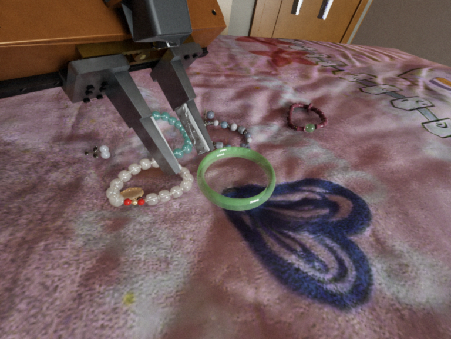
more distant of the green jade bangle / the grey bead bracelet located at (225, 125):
grey bead bracelet
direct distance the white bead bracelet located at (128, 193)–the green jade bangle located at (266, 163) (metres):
0.129
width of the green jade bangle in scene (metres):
0.073
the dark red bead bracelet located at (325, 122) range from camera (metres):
0.257
